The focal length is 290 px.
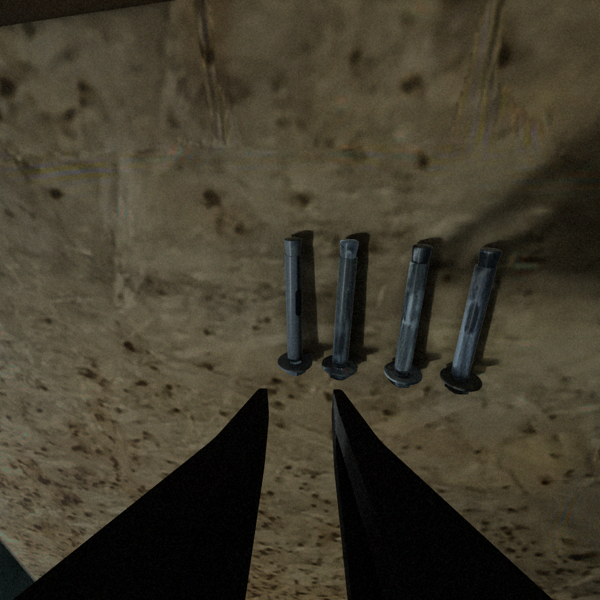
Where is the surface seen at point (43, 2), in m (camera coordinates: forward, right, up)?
(0.119, -0.105, 0.122)

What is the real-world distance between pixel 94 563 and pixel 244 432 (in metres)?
0.036

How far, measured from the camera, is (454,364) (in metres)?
0.170

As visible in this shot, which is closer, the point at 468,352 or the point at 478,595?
the point at 478,595

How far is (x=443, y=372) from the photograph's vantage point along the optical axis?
0.576ft

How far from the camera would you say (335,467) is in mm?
93

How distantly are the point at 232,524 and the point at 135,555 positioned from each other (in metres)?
0.047

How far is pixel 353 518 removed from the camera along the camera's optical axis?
79 mm

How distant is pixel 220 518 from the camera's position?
0.054 metres

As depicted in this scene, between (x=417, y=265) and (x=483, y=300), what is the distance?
0.039 m

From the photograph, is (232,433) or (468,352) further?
(468,352)

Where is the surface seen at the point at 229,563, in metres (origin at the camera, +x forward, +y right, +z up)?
(0.073, -0.018, -0.067)

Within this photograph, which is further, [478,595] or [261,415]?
[261,415]

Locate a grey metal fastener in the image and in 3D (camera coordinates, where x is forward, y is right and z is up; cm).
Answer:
[402,366], at (17.1, 6.0, -3.9)

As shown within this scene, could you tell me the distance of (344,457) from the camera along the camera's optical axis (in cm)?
7.6

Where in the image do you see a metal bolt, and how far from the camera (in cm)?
(486, 259), 14.3 cm

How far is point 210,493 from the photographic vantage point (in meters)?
0.052

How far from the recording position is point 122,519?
0.046 meters

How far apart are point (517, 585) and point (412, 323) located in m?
0.130
